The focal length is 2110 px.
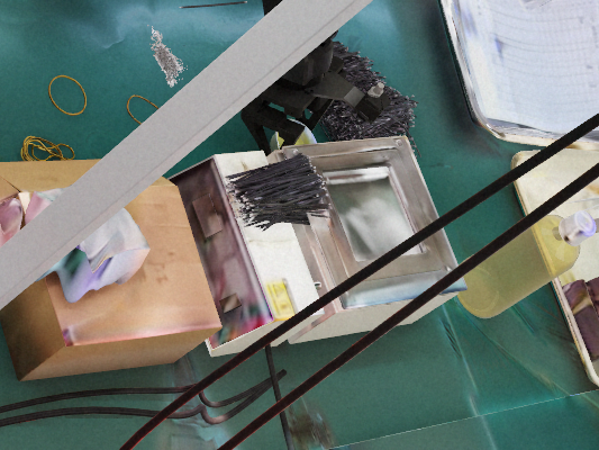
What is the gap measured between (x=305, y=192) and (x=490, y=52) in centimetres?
54.1

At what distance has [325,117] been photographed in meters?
2.337

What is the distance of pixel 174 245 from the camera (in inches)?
79.38

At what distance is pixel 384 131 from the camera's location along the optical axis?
7.730 ft

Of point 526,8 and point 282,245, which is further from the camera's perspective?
point 526,8

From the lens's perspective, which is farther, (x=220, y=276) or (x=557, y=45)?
(x=557, y=45)

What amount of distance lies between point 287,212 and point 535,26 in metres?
0.662

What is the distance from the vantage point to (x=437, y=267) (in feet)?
7.185

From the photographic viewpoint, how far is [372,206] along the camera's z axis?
218.1 cm

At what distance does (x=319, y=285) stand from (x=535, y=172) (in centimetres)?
50.2

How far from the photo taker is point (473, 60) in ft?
8.322

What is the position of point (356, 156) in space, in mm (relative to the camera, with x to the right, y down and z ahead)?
(60, -71, 2189)

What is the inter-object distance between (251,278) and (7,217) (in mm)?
262

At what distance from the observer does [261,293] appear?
2048 millimetres

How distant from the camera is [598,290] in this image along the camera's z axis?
243.5 cm

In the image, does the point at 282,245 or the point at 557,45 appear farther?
the point at 557,45

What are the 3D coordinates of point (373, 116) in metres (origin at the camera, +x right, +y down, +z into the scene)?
(0.077, -0.112, 2.173)
